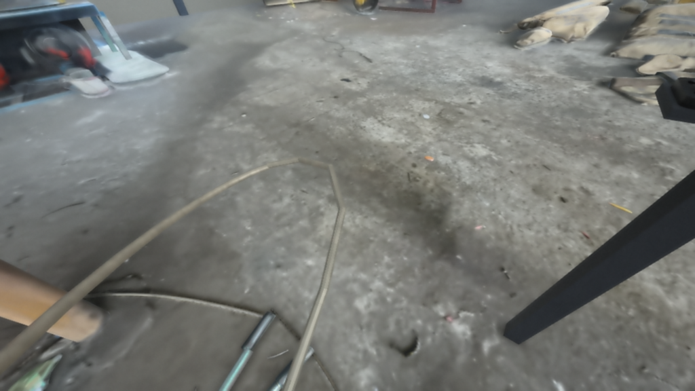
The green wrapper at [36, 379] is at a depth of 71.5 cm.
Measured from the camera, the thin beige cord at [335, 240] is 15.3 cm away.
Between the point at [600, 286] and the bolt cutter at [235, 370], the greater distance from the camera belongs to the bolt cutter at [235, 370].
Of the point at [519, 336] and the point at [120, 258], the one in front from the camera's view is the point at [120, 258].
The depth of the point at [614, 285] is 43.0 cm.
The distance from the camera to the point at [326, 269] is 14.2 cm.
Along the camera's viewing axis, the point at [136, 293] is 88.1 cm out.
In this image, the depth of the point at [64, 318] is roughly 71.5 cm.
